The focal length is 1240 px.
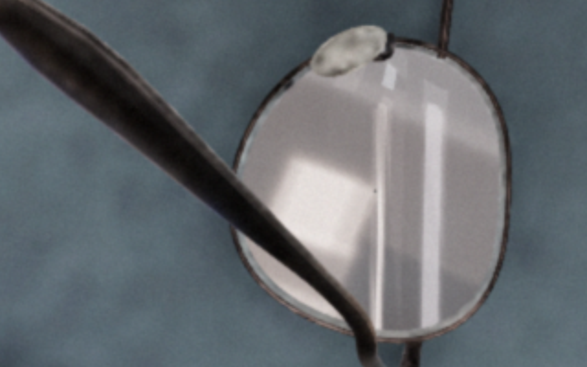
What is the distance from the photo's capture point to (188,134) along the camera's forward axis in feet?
0.320

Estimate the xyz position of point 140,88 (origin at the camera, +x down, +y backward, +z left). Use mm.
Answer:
(-7, -94, 12)

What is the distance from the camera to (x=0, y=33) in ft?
0.296

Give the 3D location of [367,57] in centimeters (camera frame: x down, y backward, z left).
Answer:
(-2.1, -20.3, -1.2)

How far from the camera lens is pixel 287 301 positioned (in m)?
0.218

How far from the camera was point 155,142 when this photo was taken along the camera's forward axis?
9.7 centimetres

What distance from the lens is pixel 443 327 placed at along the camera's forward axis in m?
0.217

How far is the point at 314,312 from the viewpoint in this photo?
218mm

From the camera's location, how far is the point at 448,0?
20.9 centimetres

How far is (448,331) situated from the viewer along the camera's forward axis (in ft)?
0.712

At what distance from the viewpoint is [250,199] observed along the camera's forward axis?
10.3 cm

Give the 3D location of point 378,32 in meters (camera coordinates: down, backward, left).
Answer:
(-0.025, -0.203, -0.014)
